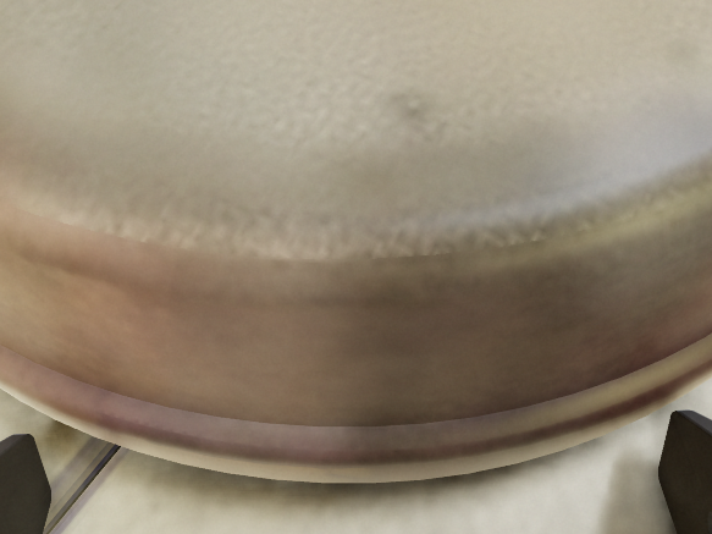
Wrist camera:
(1) The surface at <388, 479> or the surface at <237, 321>: which one is nearer the camera? Answer in JSON.
Solution: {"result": "surface at <237, 321>"}
(2) The surface at <445, 530> or the surface at <268, 340>: which one is nearer the camera? Answer in JSON.
Solution: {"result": "surface at <268, 340>"}
(3) Could you work out the distance between the surface at <445, 530> and the surface at <237, 321>? (in cm) Answer in JSON.
Solution: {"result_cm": 5.4}
(4) need distance the surface at <248, 385> to the surface at <388, 479>
(in cm) Answer in JSON.
Solution: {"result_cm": 3.0}
(5) how about the surface at <248, 385>, is it farther than 5.1 cm from the camera
Answer in JSON.
Solution: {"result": true}
(6) What's the length of the vector from the surface at <268, 340> to the surface at <154, 69>? (in cm) Answer in JSON.
Solution: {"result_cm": 3.8}
(7) Check whether the distance from the camera to the surface at <154, 69> exceeds 4 cm. Answer in JSON.
Solution: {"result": true}
(8) What's the camera's distance to the surface at <579, 403>? (in cm) Answer in JSON.
Solution: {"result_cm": 9.8}
